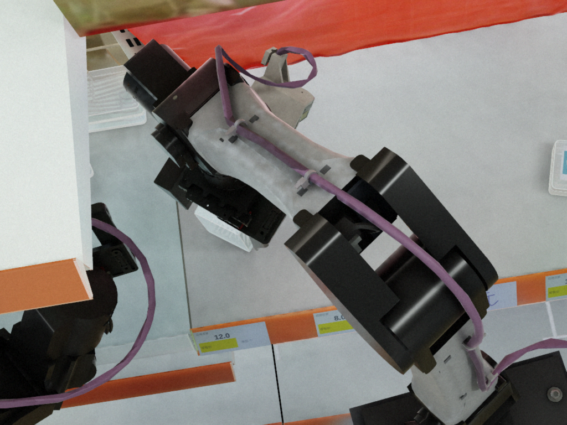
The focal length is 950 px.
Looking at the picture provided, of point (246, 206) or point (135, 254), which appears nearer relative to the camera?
point (135, 254)

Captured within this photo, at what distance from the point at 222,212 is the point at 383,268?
1.066 ft

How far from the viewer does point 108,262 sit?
929mm

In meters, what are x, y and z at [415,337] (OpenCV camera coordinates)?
(0.085, 0.080, 0.608)

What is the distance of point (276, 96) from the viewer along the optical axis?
930mm

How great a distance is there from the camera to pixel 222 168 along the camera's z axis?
73.6 cm

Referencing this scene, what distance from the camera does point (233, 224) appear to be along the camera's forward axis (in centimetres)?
92.7

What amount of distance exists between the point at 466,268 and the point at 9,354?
0.426m

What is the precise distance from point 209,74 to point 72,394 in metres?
0.286

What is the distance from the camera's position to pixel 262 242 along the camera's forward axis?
925 mm

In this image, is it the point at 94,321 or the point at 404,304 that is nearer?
the point at 404,304

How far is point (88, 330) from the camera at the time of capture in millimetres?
780

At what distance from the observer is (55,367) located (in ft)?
2.683

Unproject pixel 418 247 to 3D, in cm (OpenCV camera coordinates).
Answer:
(8.4, 2.2, 58.8)

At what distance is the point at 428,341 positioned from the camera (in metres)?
0.617

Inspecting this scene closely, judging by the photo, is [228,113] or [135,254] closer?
[228,113]

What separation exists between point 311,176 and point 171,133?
0.184m
